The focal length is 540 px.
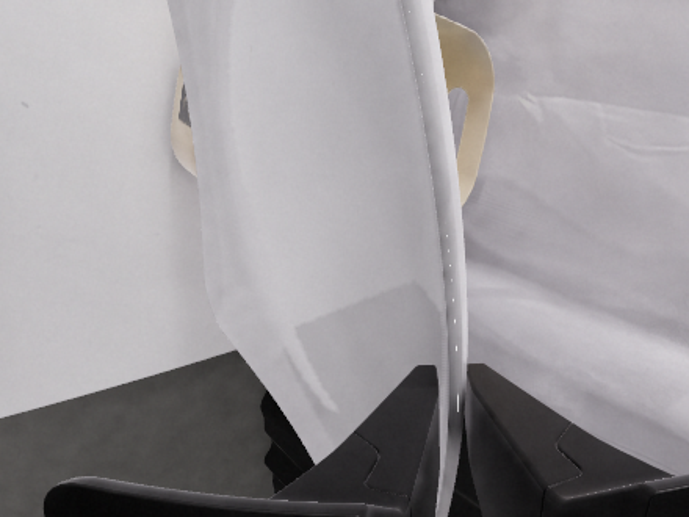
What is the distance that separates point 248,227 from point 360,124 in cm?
15.0

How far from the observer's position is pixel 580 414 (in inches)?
22.65

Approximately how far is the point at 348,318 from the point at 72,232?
13.59 inches

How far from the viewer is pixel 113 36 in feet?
1.25

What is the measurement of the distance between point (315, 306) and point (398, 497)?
0.14m

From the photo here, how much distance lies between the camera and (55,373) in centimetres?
44.4

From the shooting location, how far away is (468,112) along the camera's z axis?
0.47 metres

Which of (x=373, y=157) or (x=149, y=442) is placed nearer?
(x=373, y=157)

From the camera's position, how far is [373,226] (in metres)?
0.13

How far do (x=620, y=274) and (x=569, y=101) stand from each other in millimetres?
197

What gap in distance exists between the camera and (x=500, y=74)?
589 millimetres

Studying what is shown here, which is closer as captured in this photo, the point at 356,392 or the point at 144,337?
the point at 356,392

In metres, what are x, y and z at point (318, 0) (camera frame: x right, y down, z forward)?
(-0.008, -0.064, 0.124)

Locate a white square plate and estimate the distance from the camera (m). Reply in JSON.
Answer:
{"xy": [313, 108], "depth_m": 0.143}

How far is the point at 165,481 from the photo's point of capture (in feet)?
4.87

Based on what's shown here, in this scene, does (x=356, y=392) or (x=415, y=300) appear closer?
(x=415, y=300)

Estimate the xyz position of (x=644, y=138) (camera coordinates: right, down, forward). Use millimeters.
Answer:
(292, -115, 459)

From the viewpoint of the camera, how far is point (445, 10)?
639 millimetres
